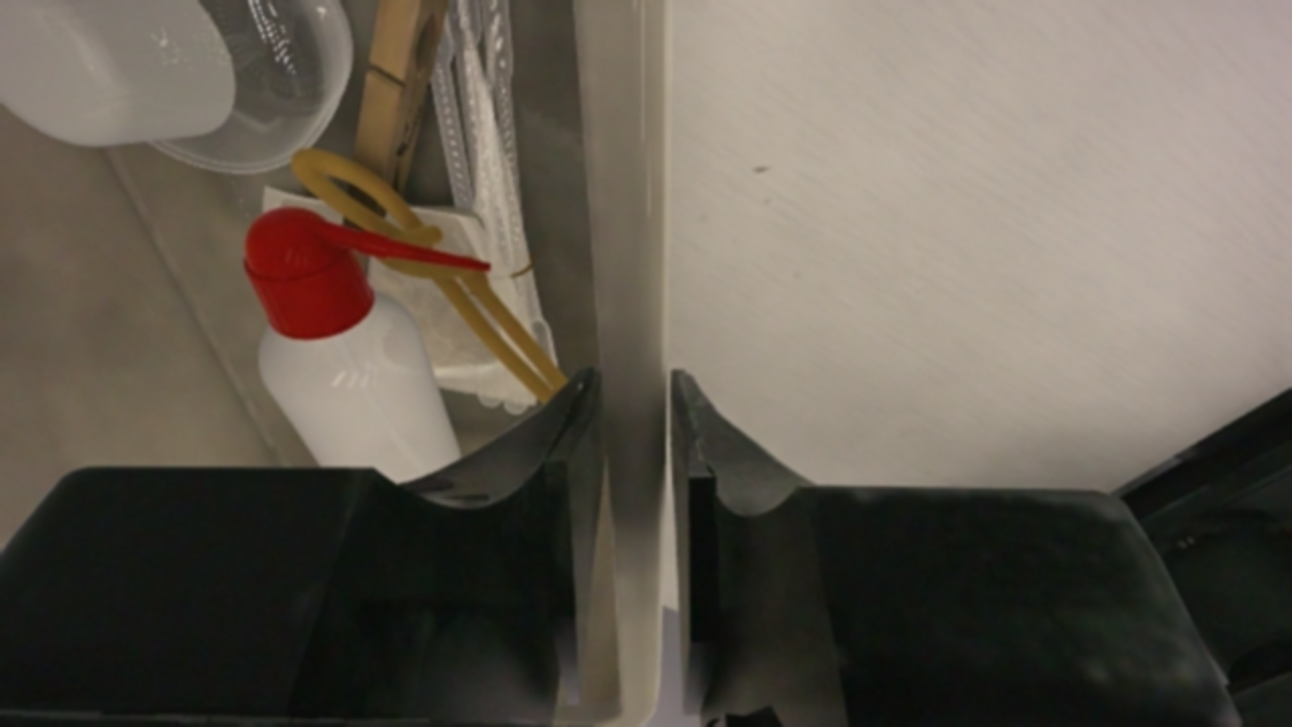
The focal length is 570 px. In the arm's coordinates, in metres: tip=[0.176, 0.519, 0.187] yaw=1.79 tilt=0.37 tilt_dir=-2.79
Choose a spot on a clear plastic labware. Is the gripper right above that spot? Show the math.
Clear plastic labware: at (485, 170)
Where the gripper would land: (664, 184)
Error right in the picture ~ -0.067 m
Error up in the picture ~ 0.011 m
Picture right, in the arm's axes = (cos(yaw), sin(yaw)) = (cos(1.79), sin(1.79)) = (-0.217, 0.976)
Picture up, in the arm's axes = (-sin(yaw), cos(yaw)) = (-0.976, -0.217)
Move = error right * picture right + error up * picture up = -0.067 * (-0.217, 0.976) + 0.011 * (-0.976, -0.217) = (0.004, -0.068) m
Target = tip + move = (0.176, 0.519) + (0.004, -0.068) = (0.180, 0.451) m
Distance to move = sqrt(0.004**2 + (-0.068)**2) = 0.068 m
Lined up (within 0.02 m)? 0.068 >= 0.02, so no
